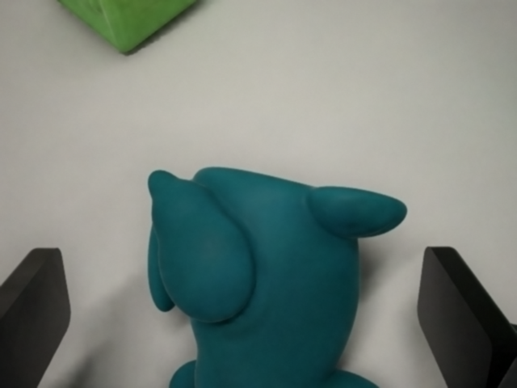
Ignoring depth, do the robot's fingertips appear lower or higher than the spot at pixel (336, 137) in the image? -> The robot's fingertips are lower in the image.
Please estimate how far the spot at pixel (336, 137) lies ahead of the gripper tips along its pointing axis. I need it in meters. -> Approximately 0.052 m.
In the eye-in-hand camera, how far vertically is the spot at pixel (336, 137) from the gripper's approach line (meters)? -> A correction of 0.018 m up.
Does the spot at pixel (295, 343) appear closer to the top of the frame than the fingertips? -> No.
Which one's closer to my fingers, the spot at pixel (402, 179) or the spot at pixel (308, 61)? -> The spot at pixel (402, 179) is nearer.
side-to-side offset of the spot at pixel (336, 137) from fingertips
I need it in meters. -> Looks like 0.030 m right.
